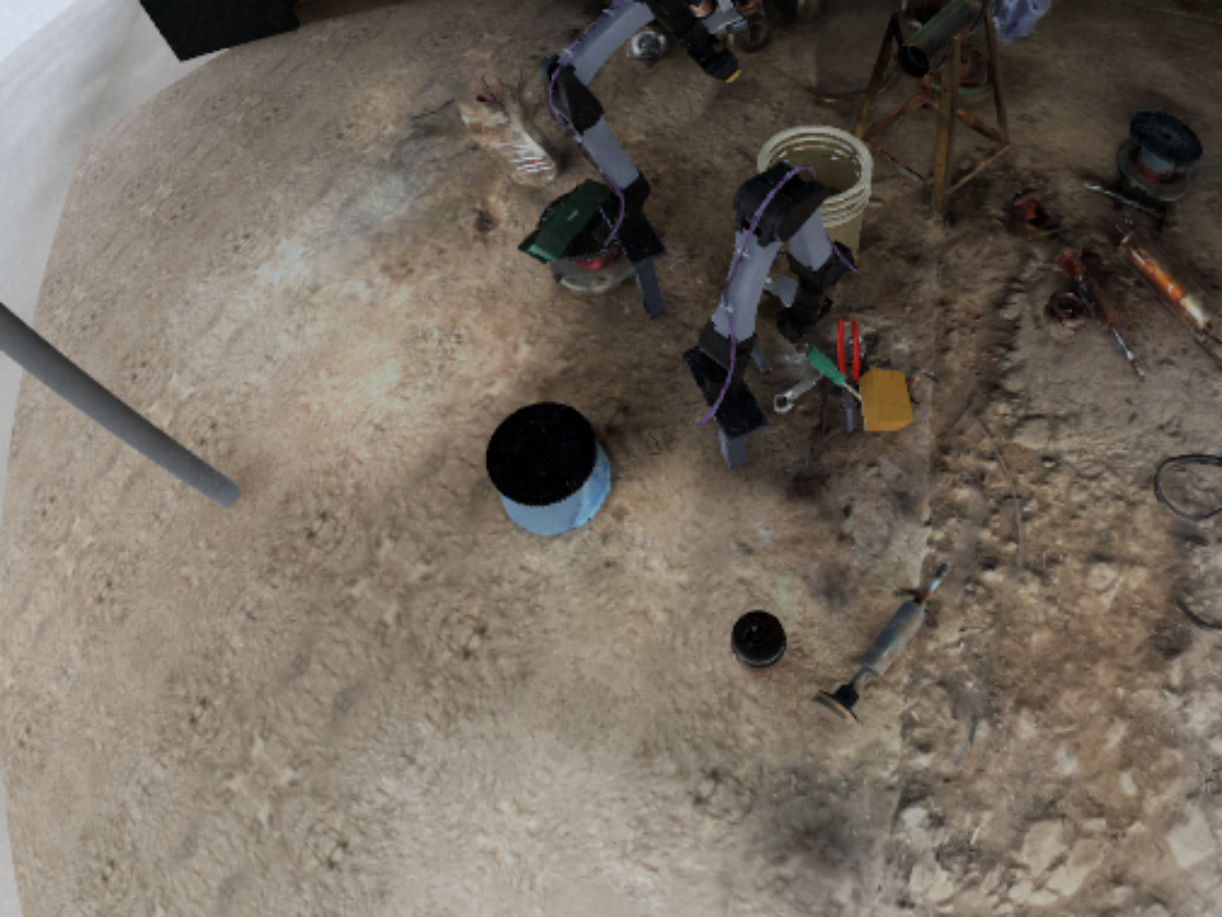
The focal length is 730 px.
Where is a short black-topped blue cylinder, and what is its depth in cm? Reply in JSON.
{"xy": [557, 482], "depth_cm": 148.7}
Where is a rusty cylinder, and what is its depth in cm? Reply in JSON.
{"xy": [1186, 289], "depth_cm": 146.8}
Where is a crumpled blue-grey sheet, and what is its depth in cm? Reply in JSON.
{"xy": [1017, 3], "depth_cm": 202.8}
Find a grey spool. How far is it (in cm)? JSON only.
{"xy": [1145, 170], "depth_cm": 174.6}
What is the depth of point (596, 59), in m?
1.163
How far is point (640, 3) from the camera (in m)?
1.121
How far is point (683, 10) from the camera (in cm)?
118.9
